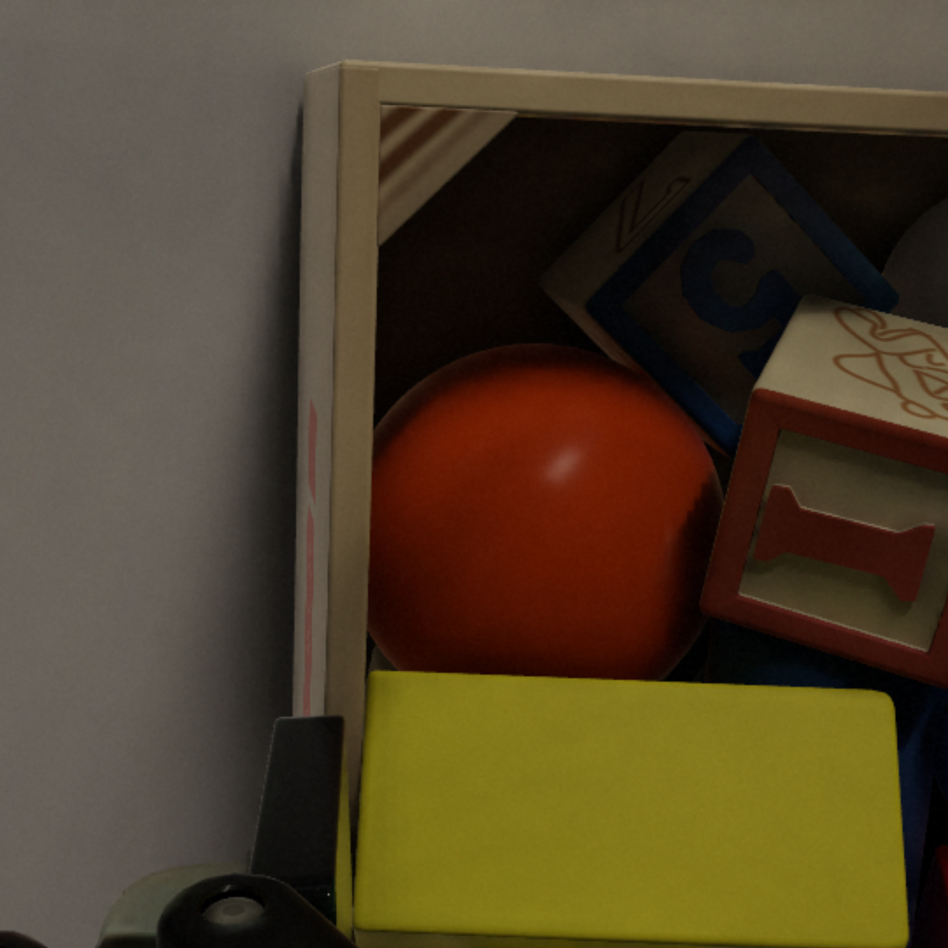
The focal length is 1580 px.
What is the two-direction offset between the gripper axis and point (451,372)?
Shift 2.2 centimetres to the left and 3.8 centimetres up.
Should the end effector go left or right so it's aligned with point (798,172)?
That's right.
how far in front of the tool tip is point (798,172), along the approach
Around 7.0 centimetres to go.
